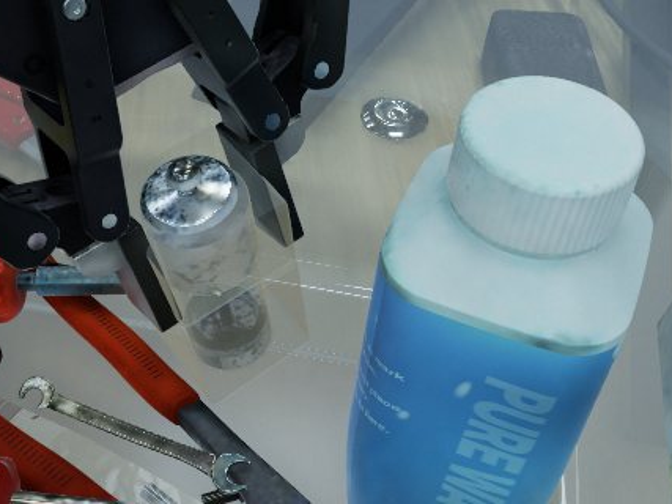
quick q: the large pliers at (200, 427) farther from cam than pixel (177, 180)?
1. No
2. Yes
2. Yes
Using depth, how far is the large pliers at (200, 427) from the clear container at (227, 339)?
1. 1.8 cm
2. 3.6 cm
2. 3.6 cm
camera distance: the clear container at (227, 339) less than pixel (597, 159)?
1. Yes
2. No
2. No
